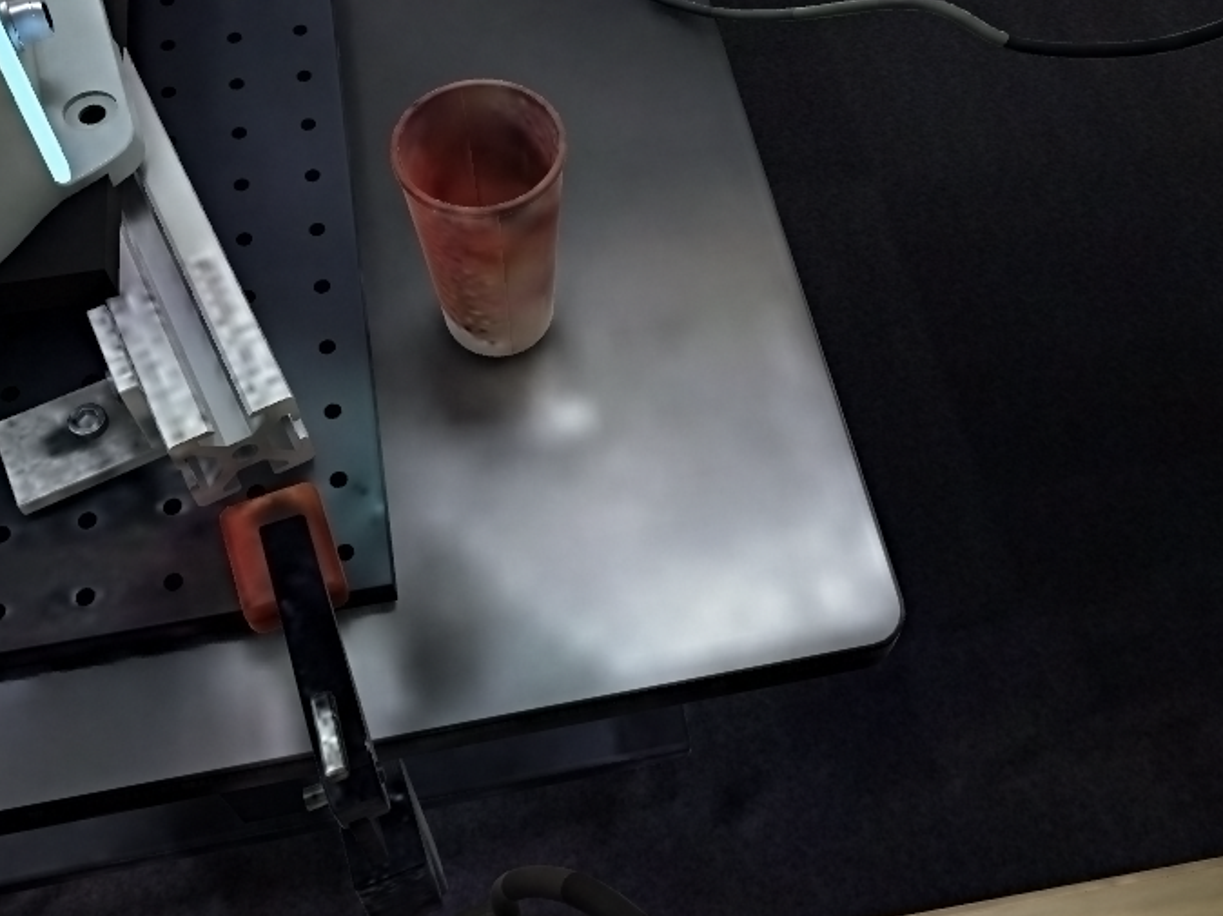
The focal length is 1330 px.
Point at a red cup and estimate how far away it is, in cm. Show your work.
Pixel: (496, 144)
Edge pixels: (419, 240), (560, 191)
Size in the image = sqrt((560 - 419)^2 + (240 - 191)^2) = 149 px
Actual size: about 4.7 cm
Distance from the camera = focal length * actual size / size in the image = 1330 * 4.7 / 149 = 42.0 cm
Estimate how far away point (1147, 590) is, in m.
1.206
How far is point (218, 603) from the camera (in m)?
0.396
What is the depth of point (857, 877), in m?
1.060
